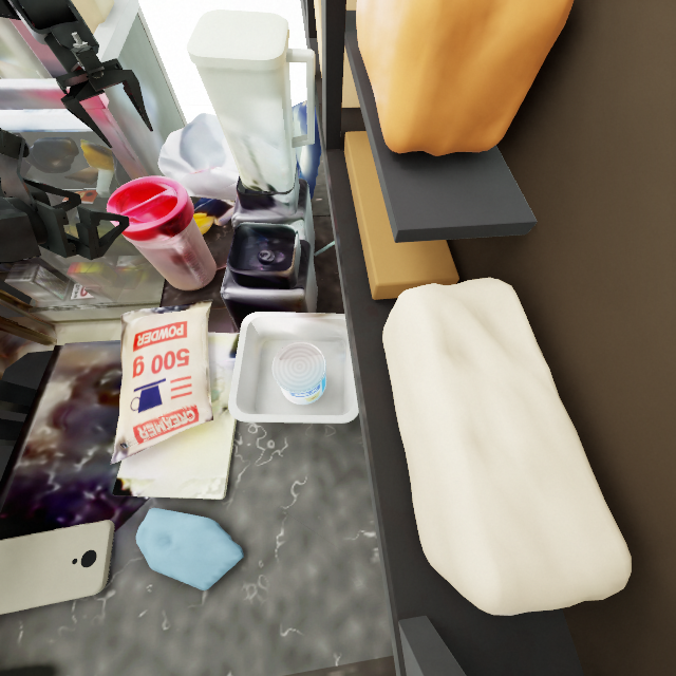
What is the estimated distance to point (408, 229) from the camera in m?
0.181

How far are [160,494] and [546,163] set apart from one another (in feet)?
1.745

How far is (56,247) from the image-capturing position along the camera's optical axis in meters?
0.382

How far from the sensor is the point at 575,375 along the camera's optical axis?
0.562 feet

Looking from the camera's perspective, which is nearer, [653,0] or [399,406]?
[653,0]

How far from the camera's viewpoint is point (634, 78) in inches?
5.06

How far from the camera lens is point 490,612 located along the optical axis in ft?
0.439

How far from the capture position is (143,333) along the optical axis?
430 mm

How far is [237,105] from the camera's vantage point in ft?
1.497

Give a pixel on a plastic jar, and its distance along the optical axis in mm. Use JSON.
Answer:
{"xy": [180, 257], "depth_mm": 683}

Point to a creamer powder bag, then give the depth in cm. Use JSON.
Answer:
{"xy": [154, 346], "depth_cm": 41.7}

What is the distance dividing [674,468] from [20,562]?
2.031 feet

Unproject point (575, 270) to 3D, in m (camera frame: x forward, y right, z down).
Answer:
(0.165, 0.138, -0.039)

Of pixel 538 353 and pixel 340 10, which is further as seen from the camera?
pixel 340 10

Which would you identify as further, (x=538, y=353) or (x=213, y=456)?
(x=213, y=456)

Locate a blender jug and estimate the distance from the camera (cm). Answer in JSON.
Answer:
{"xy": [243, 81], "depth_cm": 42.6}

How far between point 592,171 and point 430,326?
4.53 inches

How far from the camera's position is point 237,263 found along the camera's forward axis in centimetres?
57.4

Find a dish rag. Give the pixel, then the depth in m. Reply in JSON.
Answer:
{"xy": [163, 544], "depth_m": 0.353}

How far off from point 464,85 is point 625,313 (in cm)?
15.0

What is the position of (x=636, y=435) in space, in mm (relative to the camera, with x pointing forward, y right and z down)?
(141, 148, 48)
